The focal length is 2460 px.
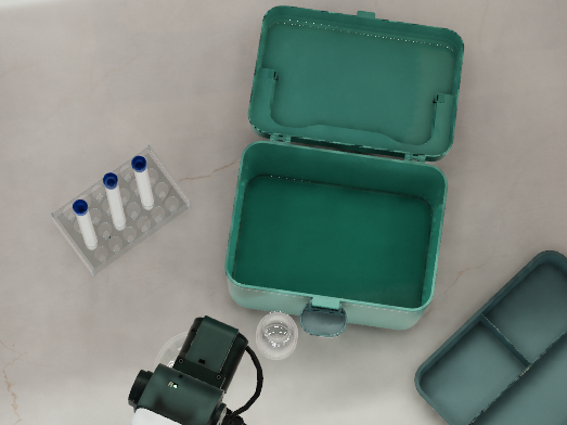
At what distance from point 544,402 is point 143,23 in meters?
0.597

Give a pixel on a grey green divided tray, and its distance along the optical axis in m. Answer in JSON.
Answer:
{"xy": [536, 387], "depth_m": 2.595}

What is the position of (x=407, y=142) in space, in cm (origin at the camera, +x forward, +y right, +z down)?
(256.1, 12.9, -7.3)

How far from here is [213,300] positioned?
2612 mm

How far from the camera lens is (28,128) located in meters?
2.651

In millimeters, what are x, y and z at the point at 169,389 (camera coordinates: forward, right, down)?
(2231, -103, 161)

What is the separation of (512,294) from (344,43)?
1.052 ft

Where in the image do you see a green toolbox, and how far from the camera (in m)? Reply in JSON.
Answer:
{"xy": [376, 210], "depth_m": 2.636}

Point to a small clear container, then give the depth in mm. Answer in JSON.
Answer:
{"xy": [269, 331], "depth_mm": 2599}

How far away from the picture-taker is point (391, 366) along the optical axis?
2599mm

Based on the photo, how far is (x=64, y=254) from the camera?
8.595 ft

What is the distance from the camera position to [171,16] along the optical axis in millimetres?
2684

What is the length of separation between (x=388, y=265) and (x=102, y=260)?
305 millimetres

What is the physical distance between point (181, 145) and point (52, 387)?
29.6cm

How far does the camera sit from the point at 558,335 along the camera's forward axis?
260.9 centimetres

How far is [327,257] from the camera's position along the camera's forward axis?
2.623 metres

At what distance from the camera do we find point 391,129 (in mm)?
2567
